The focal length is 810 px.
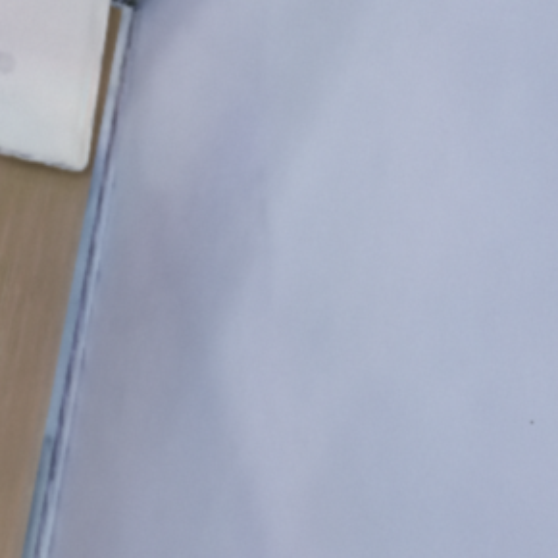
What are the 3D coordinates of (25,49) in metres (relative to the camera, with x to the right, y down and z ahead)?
(-0.404, -0.363, 1.225)

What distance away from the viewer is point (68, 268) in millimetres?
1220

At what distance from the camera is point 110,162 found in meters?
1.296

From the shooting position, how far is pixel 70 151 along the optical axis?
1.243 meters

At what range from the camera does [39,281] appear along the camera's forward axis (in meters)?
1.192

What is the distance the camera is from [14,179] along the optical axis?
1191mm

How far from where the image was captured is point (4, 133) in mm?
1189

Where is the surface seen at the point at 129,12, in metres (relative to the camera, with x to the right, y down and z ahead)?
(-0.264, -0.465, 1.355)

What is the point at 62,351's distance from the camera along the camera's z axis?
47.66 inches

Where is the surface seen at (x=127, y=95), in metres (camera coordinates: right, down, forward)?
(-0.259, -0.311, 1.332)

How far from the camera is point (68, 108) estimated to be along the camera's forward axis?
1251mm

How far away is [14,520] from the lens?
44.59 inches
